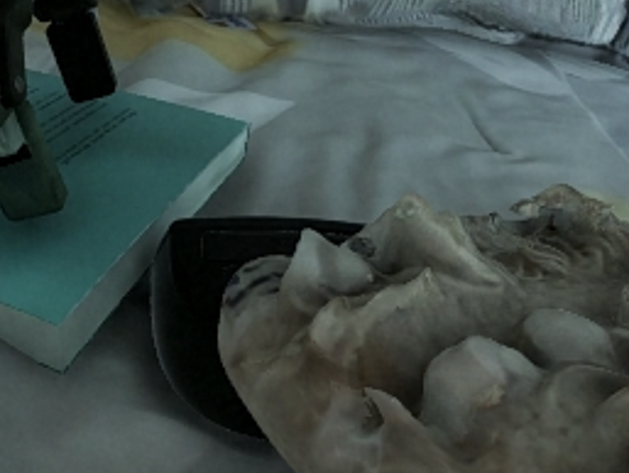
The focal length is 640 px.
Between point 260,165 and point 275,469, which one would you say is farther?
point 260,165

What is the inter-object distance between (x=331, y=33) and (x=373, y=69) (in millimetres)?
78

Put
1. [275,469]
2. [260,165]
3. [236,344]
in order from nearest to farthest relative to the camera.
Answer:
[236,344] < [275,469] < [260,165]

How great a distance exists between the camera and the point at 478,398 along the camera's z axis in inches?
3.62

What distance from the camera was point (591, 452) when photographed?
8.3 centimetres

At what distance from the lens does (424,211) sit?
11.7cm

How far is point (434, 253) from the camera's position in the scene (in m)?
0.117

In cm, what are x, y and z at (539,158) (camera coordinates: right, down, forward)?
(15.3, -5.4, 41.1)

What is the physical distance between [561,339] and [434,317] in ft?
0.075

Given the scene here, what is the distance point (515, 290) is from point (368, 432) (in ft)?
0.135

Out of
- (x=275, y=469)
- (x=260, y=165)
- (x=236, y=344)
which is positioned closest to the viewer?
(x=236, y=344)

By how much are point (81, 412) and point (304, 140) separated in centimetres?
21.8

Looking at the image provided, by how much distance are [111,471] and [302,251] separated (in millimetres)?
94

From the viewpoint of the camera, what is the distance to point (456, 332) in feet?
0.361

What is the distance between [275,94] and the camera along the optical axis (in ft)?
1.295

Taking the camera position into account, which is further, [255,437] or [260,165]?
[260,165]

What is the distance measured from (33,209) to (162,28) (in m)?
0.269

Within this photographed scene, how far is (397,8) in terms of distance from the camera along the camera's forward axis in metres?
0.547

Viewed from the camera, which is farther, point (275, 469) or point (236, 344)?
point (275, 469)

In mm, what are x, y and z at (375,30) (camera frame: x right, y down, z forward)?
(57, -188, 561)

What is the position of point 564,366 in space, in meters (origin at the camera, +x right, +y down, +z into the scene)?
(0.041, 0.021, 0.097)

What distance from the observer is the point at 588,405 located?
0.090 meters

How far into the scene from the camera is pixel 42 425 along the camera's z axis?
0.525 ft
